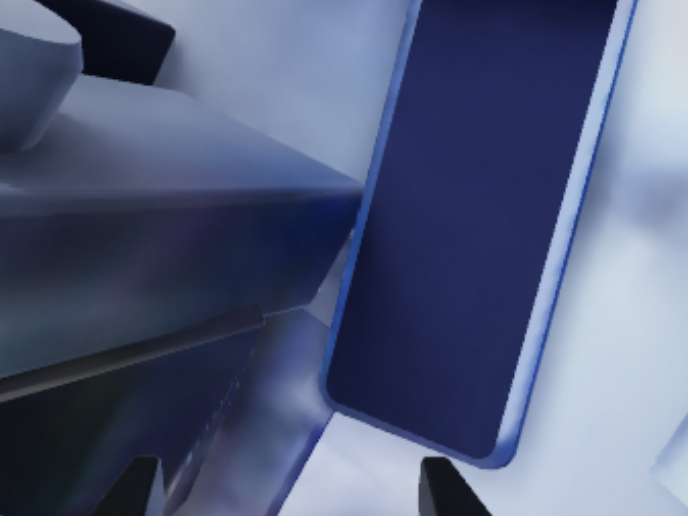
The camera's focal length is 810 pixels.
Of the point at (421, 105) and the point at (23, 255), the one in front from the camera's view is the point at (23, 255).
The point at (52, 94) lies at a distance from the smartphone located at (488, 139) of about 0.15m.
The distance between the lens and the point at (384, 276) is 0.29m.
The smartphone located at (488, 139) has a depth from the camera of 0.28m.
